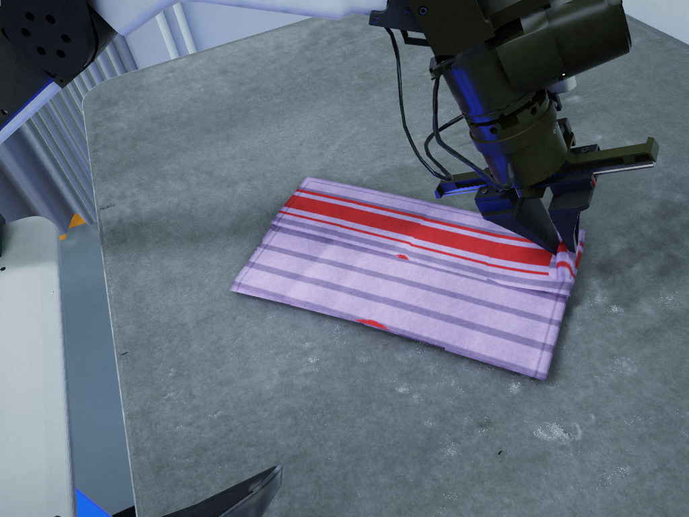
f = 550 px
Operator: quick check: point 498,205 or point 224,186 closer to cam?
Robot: Point 498,205.
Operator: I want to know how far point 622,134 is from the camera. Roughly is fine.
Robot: 61 cm.
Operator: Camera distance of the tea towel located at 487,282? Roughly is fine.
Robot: 48 cm.
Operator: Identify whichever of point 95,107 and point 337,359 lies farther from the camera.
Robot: Point 95,107.
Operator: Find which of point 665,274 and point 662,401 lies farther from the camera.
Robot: Point 665,274.
